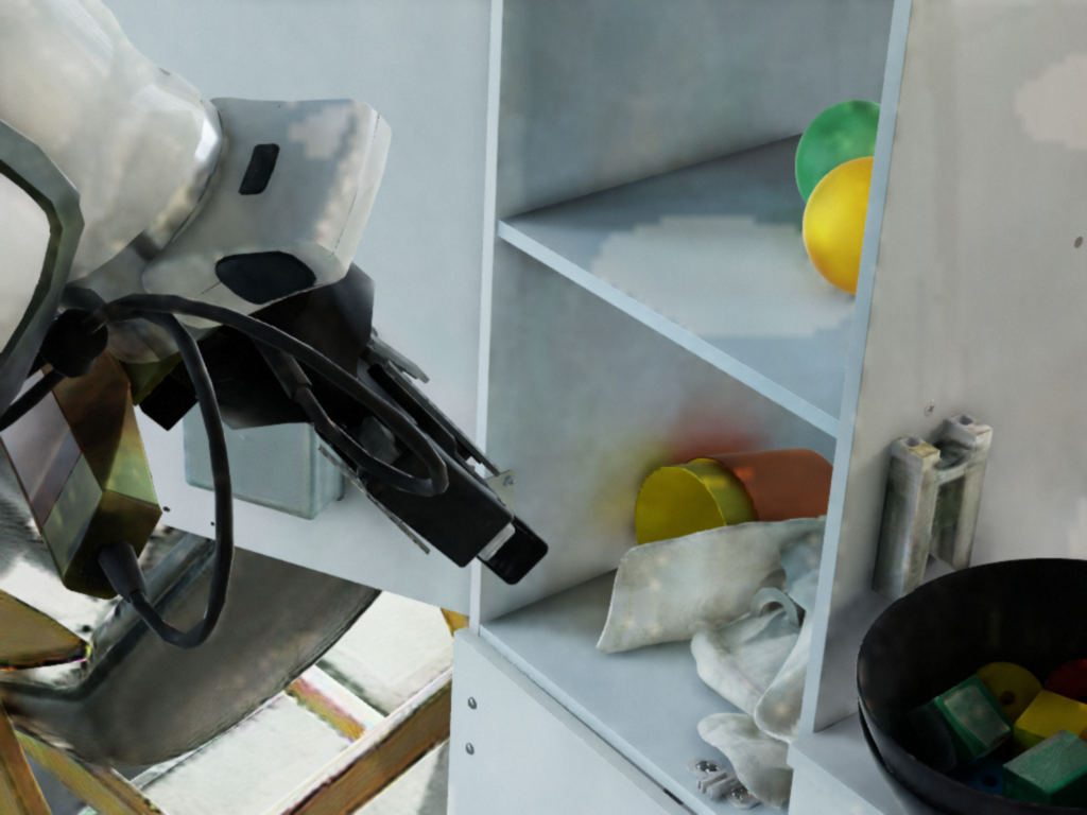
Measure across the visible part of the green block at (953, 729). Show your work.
Actual size ≈ 3.9 cm
Opposite edges: (921, 748), (998, 703)
Size in pixels = √((998 − 921)² + (748 − 703)²) = 89 px
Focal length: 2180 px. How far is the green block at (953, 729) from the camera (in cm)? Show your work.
Depth = focal length × actual size / size in pixels = 2180 × 3.9 / 89 = 95.5 cm
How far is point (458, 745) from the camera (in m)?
1.23
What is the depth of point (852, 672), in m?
0.98
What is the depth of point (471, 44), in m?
1.04
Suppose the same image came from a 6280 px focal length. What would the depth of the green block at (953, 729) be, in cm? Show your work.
Depth = focal length × actual size / size in pixels = 6280 × 3.9 / 89 = 275.2 cm
